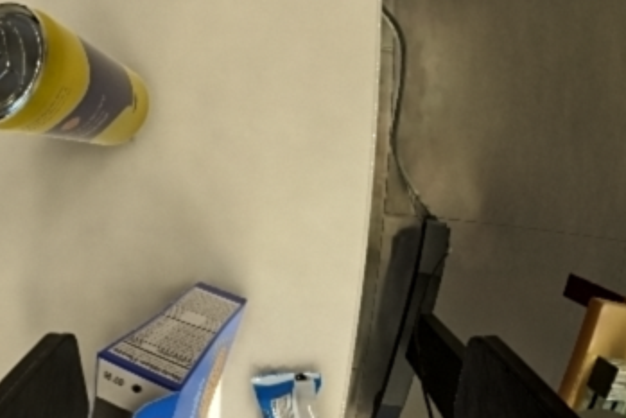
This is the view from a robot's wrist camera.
Looking down the gripper's axis, how far ahead of the tips is the blue snack box located at (167, 375)? Tell me briefly. Approximately 6.1 cm.
If the gripper were to line up with the blue snack box located at (167, 375), would it shift left or right? Answer in a sentence. That's left.
Point the gripper at the blue snack box located at (167, 375): going by the camera picture, up or down? Answer in a sentence. I'd say down.
